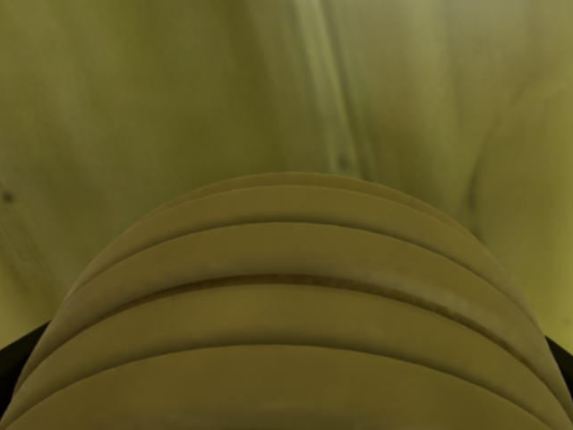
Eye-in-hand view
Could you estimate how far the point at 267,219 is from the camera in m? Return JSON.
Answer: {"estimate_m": 0.073}
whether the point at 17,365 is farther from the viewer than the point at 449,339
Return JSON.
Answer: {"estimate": true}
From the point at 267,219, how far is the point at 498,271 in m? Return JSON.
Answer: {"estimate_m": 0.032}
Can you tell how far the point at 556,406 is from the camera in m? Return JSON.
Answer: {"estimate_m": 0.067}
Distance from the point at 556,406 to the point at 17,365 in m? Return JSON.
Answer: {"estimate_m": 0.071}
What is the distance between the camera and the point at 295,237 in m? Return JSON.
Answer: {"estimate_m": 0.067}
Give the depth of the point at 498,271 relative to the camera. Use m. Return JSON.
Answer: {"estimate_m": 0.079}
